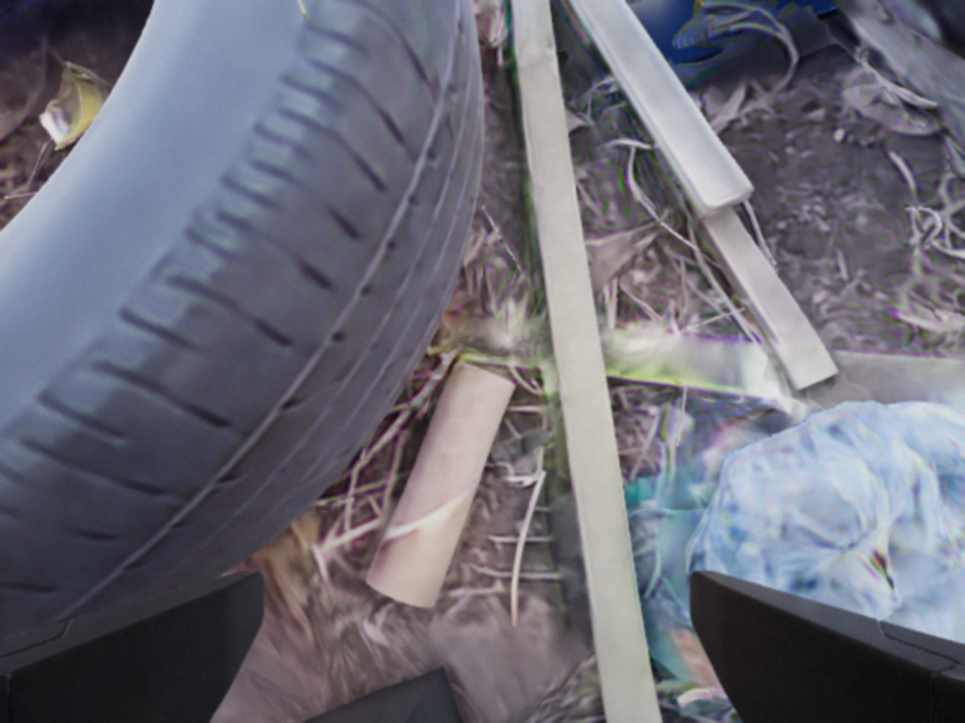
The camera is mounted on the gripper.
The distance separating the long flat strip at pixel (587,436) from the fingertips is 19.1 centimeters.
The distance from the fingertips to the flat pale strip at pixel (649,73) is 32.9 centimeters.
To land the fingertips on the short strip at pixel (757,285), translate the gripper 16.2 centimeters right, 9.4 centimeters up and 19.3 centimeters forward.
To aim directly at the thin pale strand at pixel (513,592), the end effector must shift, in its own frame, down.
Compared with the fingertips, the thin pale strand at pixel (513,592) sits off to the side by 1.8 centimeters right.
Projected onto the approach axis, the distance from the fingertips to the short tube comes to 17.1 centimeters.
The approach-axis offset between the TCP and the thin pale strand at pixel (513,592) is 17.9 centimeters.
